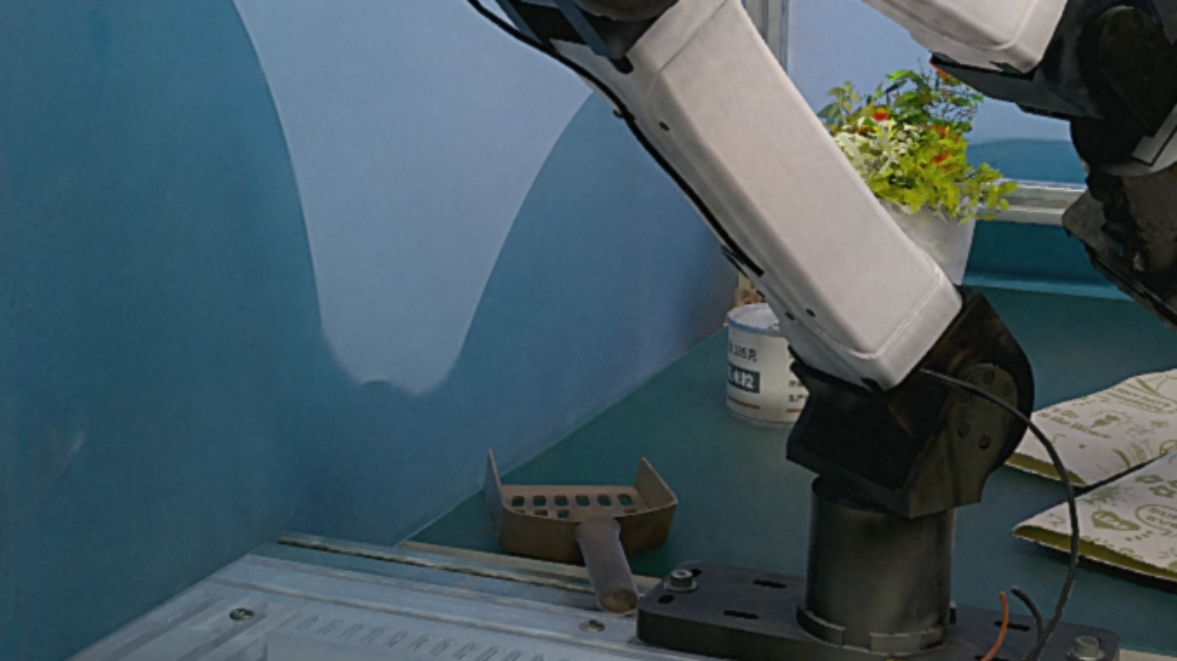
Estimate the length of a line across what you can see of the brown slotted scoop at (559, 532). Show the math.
Real span ≈ 8.7 cm
Edge pixels: (493, 529), (667, 538)
Apparent span = √((667 − 493)² + (538 − 529)²) = 174 px
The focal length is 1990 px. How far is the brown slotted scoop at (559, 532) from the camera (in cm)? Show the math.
Distance = focal length × real span ÷ apparent span = 1990 × 8.7 ÷ 174 = 99.5 cm
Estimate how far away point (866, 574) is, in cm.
82.7
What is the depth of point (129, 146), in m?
0.862
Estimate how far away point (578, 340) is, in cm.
135.9
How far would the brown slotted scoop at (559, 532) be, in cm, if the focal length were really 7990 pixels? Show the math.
Distance = focal length × real span ÷ apparent span = 7990 × 8.7 ÷ 174 = 399.5 cm
